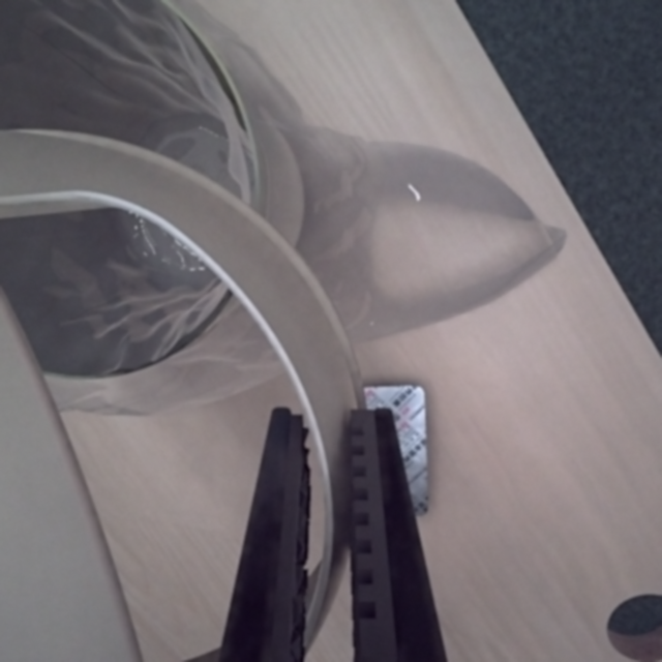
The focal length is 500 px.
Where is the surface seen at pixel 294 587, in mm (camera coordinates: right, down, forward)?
(-5, 33, 64)

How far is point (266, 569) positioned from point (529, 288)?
25.3cm

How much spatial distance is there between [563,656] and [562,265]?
10.08 inches

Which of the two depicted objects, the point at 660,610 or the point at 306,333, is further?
the point at 660,610

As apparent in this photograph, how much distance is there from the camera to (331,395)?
0.08m

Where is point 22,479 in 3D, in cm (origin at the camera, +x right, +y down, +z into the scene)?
(-2.1, 1.0, 3.5)

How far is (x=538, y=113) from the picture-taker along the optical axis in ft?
2.74

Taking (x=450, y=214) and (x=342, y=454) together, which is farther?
(x=450, y=214)

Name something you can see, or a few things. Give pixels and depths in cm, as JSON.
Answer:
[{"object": "clear plastic bag", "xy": [337, 218], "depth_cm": 21.2}]

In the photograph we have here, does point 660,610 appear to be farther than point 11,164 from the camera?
Yes

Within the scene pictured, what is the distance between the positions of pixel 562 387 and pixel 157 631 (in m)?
0.33

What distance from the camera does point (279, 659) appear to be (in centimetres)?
5.6

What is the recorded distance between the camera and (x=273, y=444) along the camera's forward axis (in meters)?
0.08

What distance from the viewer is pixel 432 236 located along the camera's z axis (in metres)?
0.28

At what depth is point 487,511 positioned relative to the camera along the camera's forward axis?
0.31 m

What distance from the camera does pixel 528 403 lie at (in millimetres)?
294

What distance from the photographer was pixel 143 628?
1.178 feet

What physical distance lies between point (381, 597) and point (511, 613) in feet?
1.06
